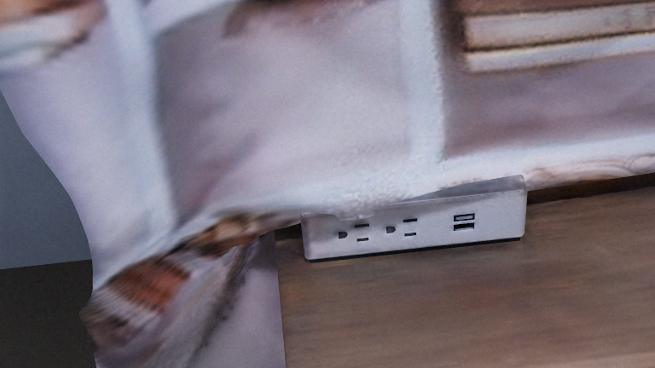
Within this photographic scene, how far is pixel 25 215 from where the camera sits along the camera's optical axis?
1.872 m

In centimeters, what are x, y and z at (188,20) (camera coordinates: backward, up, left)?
(-62.9, 8.3, 7.0)

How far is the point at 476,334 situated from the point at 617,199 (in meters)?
0.144

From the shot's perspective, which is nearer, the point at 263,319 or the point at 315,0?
the point at 315,0

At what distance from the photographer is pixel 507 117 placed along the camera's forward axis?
0.741m

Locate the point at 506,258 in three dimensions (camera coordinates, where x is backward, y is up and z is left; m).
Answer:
(-0.783, -0.047, -0.112)

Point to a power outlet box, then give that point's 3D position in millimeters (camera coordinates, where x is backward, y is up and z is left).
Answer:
[339, 239], at (-774, -35, -8)

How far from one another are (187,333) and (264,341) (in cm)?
5.9

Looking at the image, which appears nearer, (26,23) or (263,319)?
(26,23)

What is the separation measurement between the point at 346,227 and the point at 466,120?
10.0 centimetres

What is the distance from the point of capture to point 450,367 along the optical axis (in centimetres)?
72.9

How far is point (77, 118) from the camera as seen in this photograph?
63.4cm

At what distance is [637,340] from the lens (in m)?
0.735

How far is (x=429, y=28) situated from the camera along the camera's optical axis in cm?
70.5

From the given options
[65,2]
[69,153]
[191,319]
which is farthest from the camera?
[191,319]

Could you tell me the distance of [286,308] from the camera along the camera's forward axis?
0.765m

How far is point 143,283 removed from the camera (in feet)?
2.532

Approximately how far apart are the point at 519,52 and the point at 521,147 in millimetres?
66
